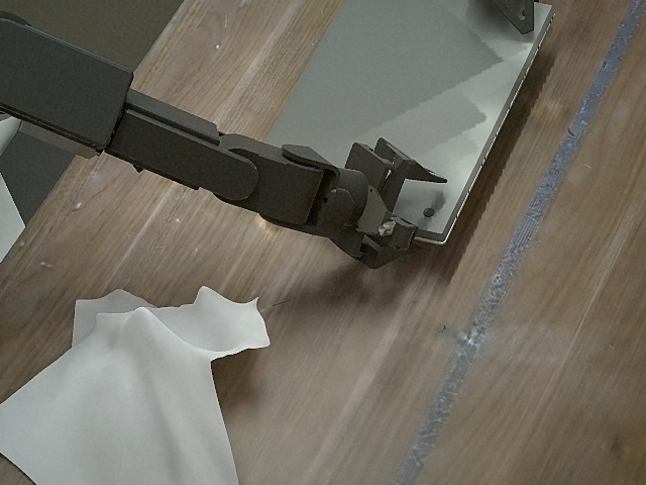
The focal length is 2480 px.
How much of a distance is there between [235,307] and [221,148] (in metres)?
0.164

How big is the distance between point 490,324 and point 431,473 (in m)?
0.196

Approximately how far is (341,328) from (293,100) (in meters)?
0.296

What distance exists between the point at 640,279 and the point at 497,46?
313 millimetres

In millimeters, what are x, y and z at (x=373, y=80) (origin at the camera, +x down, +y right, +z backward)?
(-176, 56, -2700)

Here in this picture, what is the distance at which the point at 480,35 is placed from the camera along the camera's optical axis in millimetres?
2729

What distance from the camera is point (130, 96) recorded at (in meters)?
2.418

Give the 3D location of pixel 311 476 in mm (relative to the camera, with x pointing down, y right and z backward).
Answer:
(228, -11, -2416)

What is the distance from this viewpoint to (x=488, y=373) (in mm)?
2508

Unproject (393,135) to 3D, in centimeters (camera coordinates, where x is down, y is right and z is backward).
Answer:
(-11.3, 7.5, -263.9)

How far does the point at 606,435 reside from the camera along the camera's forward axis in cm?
246.9

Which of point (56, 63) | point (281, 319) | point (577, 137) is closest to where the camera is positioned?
point (56, 63)

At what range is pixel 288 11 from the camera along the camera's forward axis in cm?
280.5

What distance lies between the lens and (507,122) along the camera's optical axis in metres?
2.722

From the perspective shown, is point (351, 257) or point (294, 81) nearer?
point (351, 257)

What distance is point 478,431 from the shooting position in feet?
8.077

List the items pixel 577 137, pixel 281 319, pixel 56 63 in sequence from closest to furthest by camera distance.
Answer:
pixel 56 63 → pixel 281 319 → pixel 577 137

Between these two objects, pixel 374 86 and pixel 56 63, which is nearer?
pixel 56 63

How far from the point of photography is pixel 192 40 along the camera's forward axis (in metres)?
2.767

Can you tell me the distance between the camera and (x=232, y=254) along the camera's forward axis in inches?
101.65

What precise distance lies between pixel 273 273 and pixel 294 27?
352mm

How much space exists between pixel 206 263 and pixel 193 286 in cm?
3.4

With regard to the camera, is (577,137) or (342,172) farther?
(577,137)
